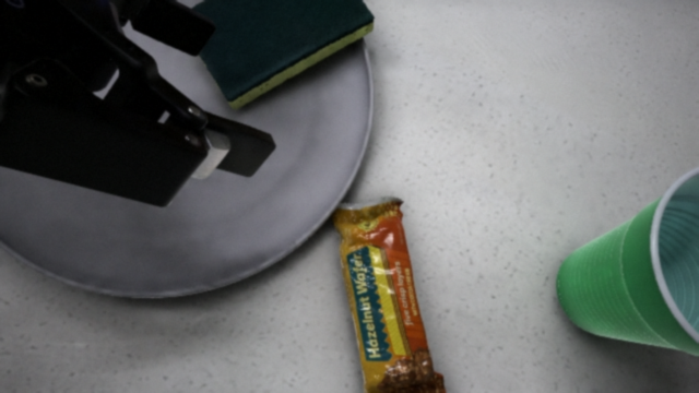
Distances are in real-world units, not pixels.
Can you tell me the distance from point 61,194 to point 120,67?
0.548 feet

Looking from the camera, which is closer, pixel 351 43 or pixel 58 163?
pixel 58 163

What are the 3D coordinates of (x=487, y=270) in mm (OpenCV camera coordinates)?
(90, 48, 325)

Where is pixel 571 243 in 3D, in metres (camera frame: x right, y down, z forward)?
(0.149, 0.032, 0.337)

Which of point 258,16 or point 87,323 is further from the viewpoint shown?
point 258,16

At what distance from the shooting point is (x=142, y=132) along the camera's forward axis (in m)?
0.15

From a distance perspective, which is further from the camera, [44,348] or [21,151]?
[44,348]

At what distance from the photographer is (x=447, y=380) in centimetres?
30.4

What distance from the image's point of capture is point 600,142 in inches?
14.21

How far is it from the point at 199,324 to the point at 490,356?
178mm

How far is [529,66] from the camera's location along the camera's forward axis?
372 mm

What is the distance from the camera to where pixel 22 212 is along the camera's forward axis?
0.969 ft

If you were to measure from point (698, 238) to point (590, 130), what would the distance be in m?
0.11

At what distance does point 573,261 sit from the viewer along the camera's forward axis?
0.31 meters

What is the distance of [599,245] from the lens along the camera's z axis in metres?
0.28

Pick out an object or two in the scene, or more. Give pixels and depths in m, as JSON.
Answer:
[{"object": "orange candy bar", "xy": [389, 325], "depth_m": 0.283}]

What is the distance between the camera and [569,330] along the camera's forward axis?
32.0 centimetres

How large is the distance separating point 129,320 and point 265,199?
106 millimetres
